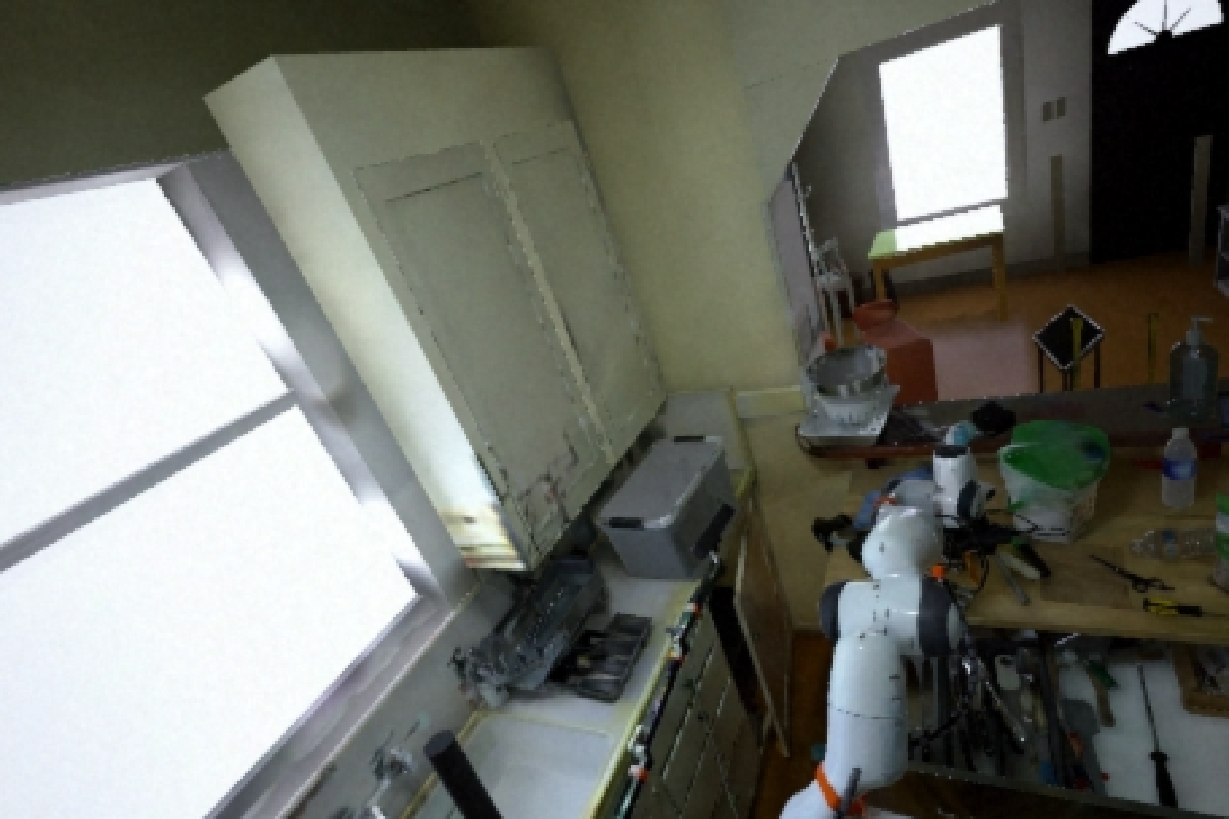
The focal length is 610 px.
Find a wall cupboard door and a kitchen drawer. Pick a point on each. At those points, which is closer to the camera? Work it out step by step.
Wall cupboard door: at (421, 203), depth ~ 131.8 cm
Kitchen drawer: at (685, 758), depth ~ 167.5 cm
Comparison: 131.8 < 167.5
Closer to the camera: wall cupboard door
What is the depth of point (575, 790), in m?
1.538
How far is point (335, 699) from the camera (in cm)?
139.5
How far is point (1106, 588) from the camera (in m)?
1.376
